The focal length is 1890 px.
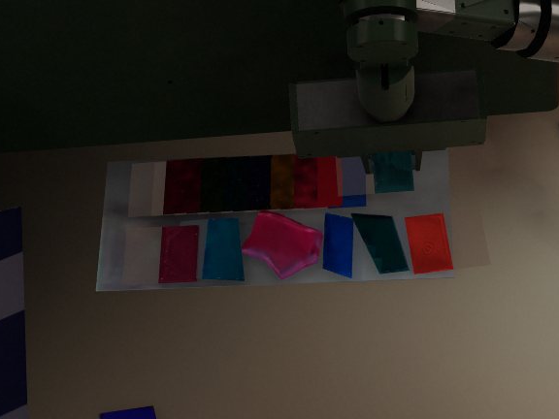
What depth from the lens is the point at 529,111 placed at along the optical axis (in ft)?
5.400

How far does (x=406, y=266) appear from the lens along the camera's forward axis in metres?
1.618

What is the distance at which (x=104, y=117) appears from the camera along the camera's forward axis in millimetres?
1638

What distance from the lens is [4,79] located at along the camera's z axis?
5.234 ft

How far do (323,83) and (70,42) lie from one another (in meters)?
0.221

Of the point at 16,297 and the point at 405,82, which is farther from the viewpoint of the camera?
the point at 16,297

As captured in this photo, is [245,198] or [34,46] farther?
[245,198]

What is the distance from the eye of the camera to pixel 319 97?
4.908ft

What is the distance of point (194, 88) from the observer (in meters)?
1.611

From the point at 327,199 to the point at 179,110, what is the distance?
0.155 meters

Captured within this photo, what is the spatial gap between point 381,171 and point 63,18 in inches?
12.16

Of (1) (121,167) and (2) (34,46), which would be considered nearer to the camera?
(2) (34,46)

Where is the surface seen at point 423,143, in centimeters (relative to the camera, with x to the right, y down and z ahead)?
(11.7, -5.4, 153.4)

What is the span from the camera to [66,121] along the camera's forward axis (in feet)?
5.382

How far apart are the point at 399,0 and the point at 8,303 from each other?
0.492 metres

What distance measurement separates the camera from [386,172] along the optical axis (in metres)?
1.640

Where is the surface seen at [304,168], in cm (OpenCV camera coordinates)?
(2.2, -3.7, 169.4)
